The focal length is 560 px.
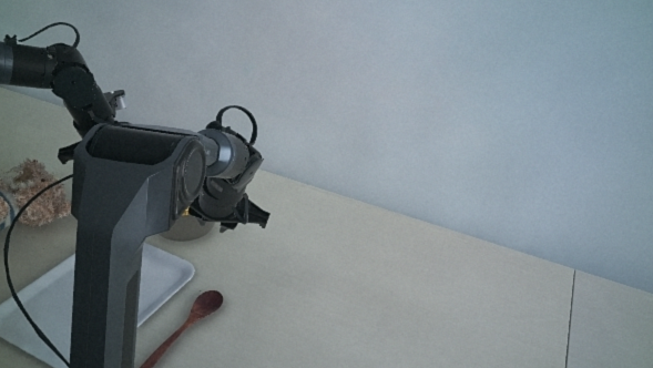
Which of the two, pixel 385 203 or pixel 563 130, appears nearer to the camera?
pixel 563 130

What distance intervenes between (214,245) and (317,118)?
328mm

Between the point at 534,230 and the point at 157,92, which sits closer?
the point at 534,230

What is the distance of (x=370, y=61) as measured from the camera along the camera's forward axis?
3.381ft

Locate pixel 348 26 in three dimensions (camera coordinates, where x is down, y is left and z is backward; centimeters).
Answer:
(-28.7, -4.0, -101.6)

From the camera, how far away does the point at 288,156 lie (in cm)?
121.3

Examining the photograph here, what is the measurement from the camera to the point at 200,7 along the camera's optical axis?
3.697 feet

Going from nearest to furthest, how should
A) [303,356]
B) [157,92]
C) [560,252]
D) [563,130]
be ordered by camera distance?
[303,356], [563,130], [560,252], [157,92]

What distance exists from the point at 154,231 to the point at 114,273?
1.78 inches

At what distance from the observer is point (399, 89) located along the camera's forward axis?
40.67 inches

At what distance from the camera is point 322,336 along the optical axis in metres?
0.86

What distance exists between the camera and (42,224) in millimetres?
1020

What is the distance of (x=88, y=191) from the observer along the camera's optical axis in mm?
454

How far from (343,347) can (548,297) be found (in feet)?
1.28

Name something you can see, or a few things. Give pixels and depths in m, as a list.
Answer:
- brown wooden spoon (210, 297): 0.903 m

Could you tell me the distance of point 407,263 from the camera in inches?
40.48

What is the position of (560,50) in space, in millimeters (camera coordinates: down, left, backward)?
(-213, -373, -888)

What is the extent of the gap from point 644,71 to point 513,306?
0.43 meters
